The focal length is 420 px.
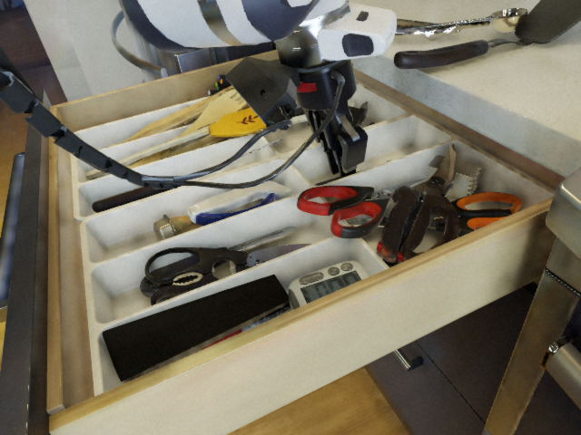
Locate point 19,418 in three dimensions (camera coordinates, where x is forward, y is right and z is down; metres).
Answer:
(0.255, -0.164, 0.121)

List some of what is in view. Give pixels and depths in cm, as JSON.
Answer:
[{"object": "dark spatula", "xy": [545, 25], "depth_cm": 53.1}, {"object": "red handled scissors", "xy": [341, 207], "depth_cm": 47.4}, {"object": "dark handled poultry shears", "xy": [395, 233], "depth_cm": 42.5}, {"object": "long black case", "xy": [166, 337], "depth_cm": 40.1}, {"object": "yellow spatula", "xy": [226, 126], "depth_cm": 66.8}]

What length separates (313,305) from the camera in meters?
0.332

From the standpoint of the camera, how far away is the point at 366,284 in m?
0.344

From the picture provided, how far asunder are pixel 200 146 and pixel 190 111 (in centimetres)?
13.2

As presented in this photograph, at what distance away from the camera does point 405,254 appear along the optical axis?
0.407m

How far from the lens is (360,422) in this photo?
107.6cm

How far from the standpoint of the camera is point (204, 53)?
33.21 inches

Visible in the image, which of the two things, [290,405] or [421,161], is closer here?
[421,161]

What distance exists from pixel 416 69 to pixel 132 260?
0.401 metres

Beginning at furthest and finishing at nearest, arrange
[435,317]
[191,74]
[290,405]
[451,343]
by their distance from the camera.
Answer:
[290,405]
[191,74]
[451,343]
[435,317]

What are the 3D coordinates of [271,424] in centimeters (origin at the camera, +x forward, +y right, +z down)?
(109.5, -4.8, 53.7)

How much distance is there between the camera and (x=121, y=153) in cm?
68.8

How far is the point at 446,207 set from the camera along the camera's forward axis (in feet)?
1.521

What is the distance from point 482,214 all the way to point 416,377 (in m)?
0.493

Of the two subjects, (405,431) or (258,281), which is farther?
(405,431)

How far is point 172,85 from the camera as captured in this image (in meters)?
0.790

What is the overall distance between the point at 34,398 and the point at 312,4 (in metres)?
0.364
